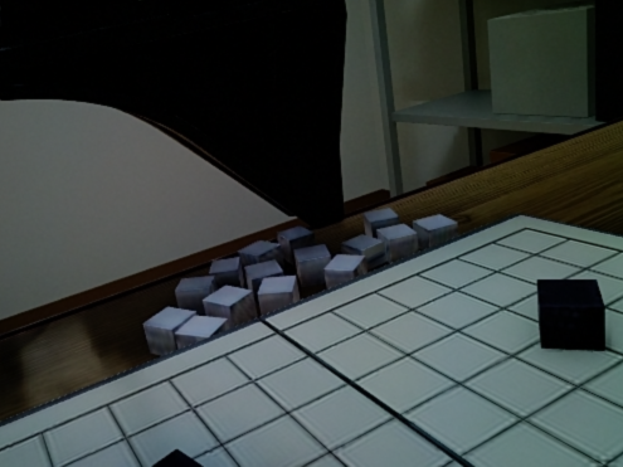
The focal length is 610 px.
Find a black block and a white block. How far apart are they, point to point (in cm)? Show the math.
Black block: at (559, 314), depth ≈ 11.6 cm
White block: at (165, 336), depth ≈ 17.2 cm
Offset across the image ≈ 8.3 cm
Depth offset = 17.2 − 11.6 = 5.6 cm
Total distance = √(offset across the image² + depth offset²) = √(8.3² + 5.6²) = 10.0 cm
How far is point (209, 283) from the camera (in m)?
0.197
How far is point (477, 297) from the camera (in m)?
0.144
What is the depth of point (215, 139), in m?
0.191
